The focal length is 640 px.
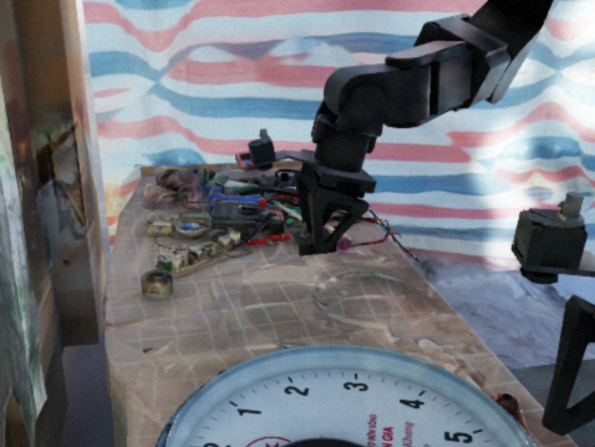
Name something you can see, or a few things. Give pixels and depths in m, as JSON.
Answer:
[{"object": "long brown circuit board", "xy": [178, 268], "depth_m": 0.899}, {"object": "tape roll", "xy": [156, 287], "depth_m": 0.828}]

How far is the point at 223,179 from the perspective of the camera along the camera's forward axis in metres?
1.238

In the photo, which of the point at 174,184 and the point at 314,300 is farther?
the point at 174,184

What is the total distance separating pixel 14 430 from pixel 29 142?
1.655 ft

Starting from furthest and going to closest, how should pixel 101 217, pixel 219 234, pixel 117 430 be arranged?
pixel 101 217
pixel 219 234
pixel 117 430

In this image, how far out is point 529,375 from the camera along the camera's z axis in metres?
1.098

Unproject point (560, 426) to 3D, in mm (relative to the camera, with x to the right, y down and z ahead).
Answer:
(154, 119, 388)

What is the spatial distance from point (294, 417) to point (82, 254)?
3.577 ft

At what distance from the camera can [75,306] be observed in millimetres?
1553

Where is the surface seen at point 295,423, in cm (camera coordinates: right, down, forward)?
(-0.2, 16.7, 54.1)

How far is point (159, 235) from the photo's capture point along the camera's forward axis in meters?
1.028

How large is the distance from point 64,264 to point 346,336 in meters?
0.970

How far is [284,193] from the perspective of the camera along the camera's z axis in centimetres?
115.1

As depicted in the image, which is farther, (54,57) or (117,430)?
(54,57)

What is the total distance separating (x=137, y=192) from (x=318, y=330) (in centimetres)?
61.0

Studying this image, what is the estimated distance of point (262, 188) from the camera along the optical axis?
3.991 feet

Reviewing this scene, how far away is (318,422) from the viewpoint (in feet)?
1.780

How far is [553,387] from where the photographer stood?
382mm
